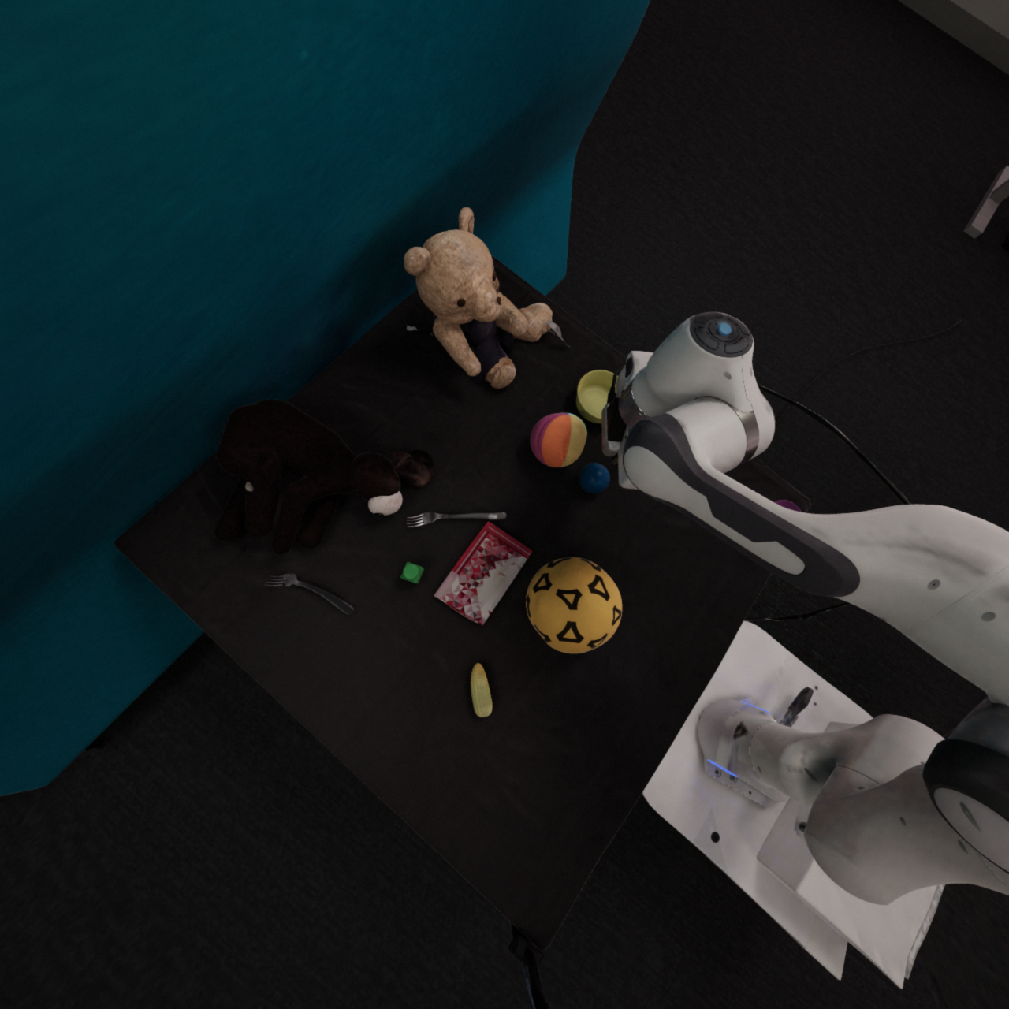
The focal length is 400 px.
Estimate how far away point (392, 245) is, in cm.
73.8
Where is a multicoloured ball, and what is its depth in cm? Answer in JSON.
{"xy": [564, 432], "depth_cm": 74.5}
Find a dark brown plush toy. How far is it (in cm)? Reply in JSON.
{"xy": [251, 442], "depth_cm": 63.5}
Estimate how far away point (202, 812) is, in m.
1.062
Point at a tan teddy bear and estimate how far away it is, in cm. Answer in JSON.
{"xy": [439, 269], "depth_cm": 66.1}
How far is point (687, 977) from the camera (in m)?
1.109
